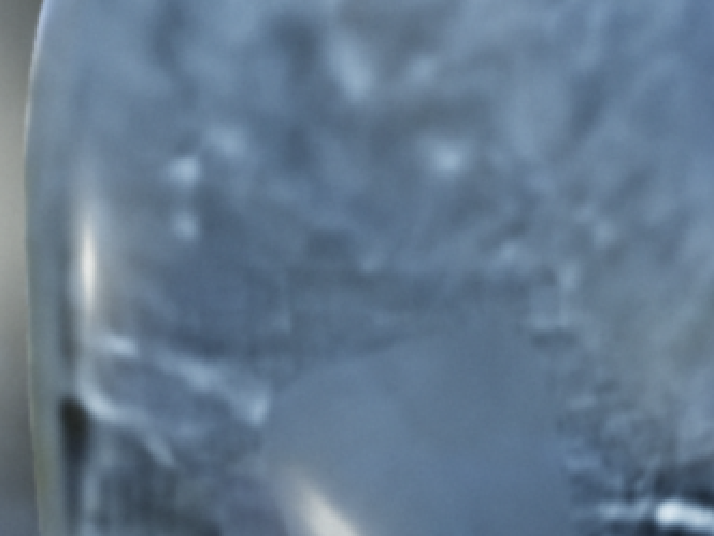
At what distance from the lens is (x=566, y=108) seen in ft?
0.225

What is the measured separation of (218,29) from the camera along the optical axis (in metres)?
0.063

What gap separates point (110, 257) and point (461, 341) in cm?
2.8

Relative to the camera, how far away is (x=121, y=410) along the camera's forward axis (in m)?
0.065

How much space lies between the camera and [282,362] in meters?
0.065

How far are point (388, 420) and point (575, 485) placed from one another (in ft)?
0.057

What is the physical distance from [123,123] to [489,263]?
3.0 cm

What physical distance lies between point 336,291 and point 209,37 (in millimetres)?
21

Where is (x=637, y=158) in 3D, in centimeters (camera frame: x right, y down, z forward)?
(2.2, -0.9, 7.1)

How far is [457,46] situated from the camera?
0.066 m

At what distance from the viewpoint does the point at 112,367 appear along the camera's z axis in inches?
2.52

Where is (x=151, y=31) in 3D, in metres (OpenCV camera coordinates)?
(-0.015, -0.018, 0.062)

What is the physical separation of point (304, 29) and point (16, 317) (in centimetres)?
7.1

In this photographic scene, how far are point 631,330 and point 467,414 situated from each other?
1.5cm

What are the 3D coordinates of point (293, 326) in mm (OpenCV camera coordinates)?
(-5, 4, 65)

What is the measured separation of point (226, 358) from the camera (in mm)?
65

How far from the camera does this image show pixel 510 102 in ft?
0.221

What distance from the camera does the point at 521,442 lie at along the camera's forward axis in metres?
0.071
